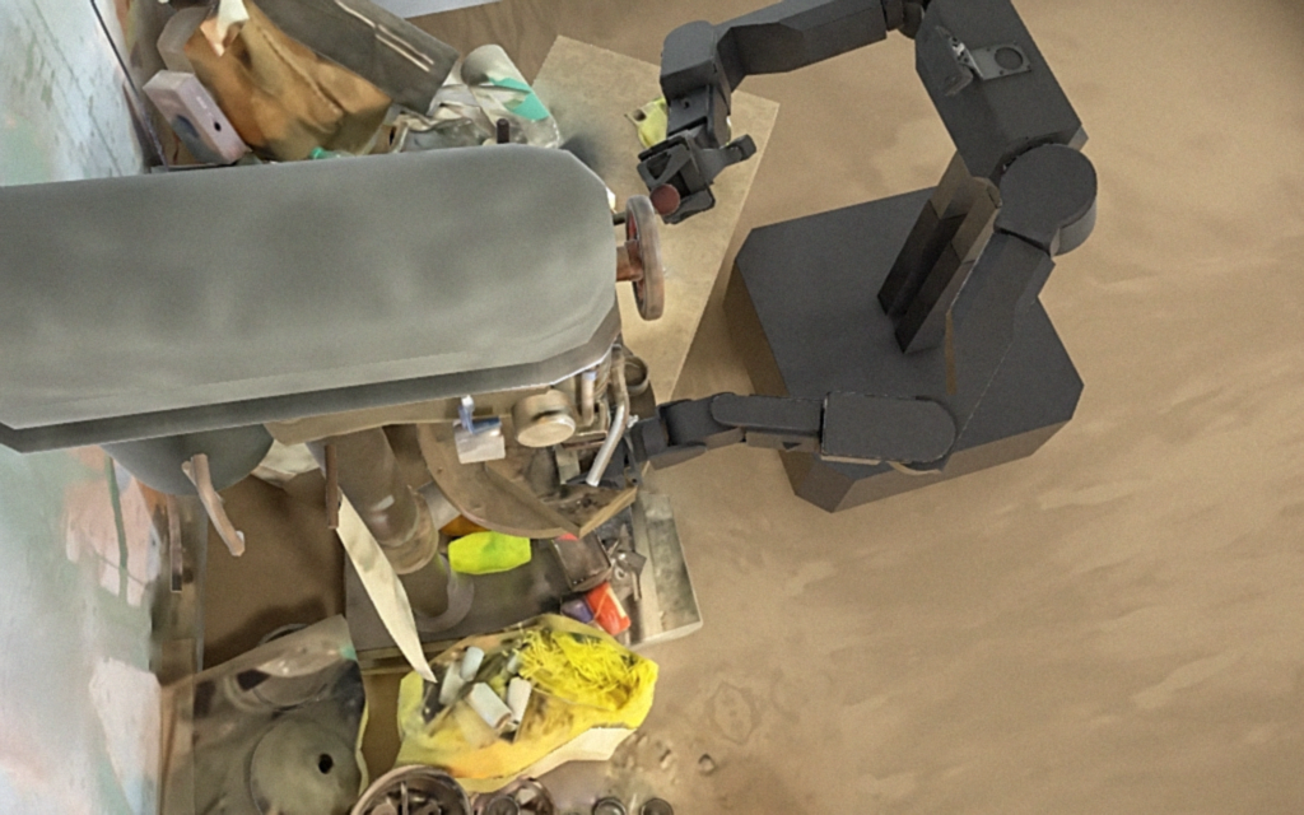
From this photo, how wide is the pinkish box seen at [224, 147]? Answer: 0.3 ft
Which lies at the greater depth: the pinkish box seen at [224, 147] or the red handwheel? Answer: the pinkish box
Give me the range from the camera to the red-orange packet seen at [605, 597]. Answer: 6.3 ft
